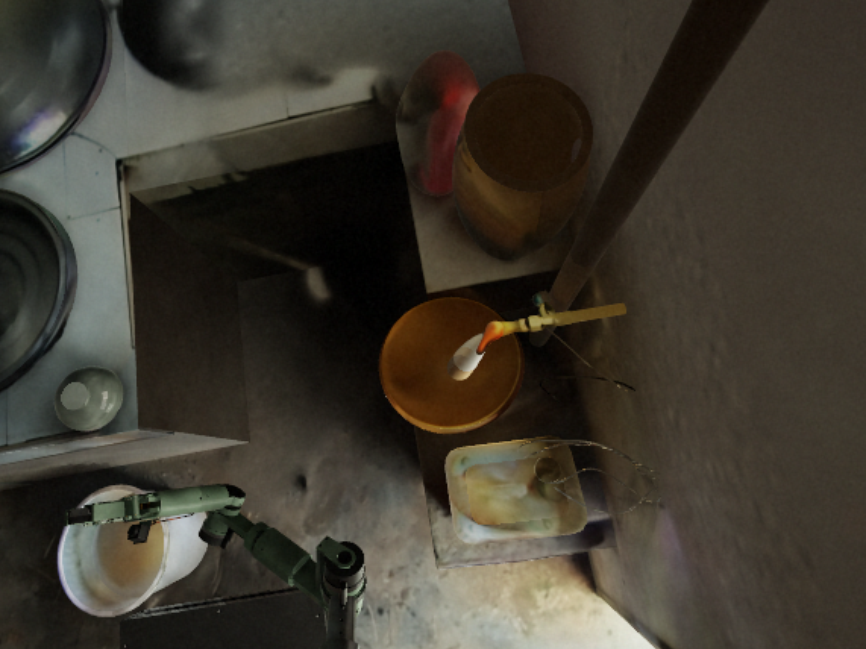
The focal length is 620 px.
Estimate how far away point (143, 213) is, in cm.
155.5
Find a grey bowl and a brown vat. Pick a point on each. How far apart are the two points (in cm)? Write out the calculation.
Grey bowl: at (78, 399), depth ≈ 129.3 cm
Brown vat: at (523, 152), depth ≈ 132.9 cm
Offset across the image ≈ 108.0 cm
Depth offset = 132.9 - 129.3 = 3.6 cm
Distance = √(offset across the image² + depth offset²) = √(108.0² + 3.6²) = 108.1 cm
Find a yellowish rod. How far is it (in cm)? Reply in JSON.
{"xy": [555, 319], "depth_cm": 105.8}
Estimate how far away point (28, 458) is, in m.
1.486
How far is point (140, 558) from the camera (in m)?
1.776
